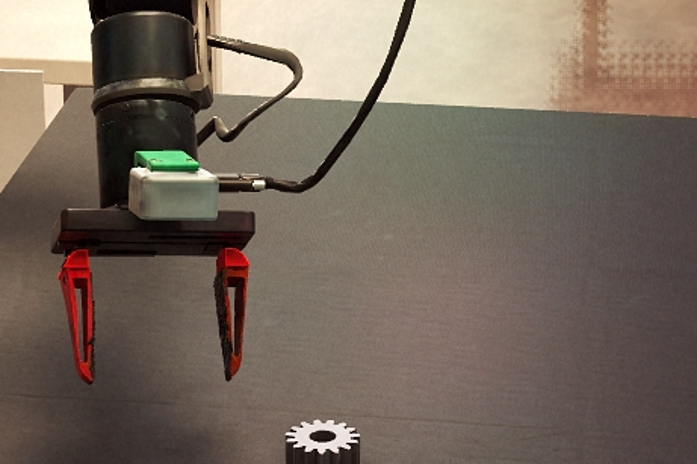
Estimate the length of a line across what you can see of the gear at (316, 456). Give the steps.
True size ~ 4.2 cm
Opposite edges: (285, 456), (359, 456)
Size in the image = 359 - 285 = 74 px
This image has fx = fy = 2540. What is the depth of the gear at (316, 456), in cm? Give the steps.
Distance from the camera = focal length * true size / size in the image = 2540 * 4.2 / 74 = 144.2 cm
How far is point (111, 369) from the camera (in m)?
1.59
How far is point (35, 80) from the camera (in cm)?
234.7
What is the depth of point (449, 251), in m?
1.75
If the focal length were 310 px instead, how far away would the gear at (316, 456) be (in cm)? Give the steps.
Distance from the camera = focal length * true size / size in the image = 310 * 4.2 / 74 = 17.6 cm
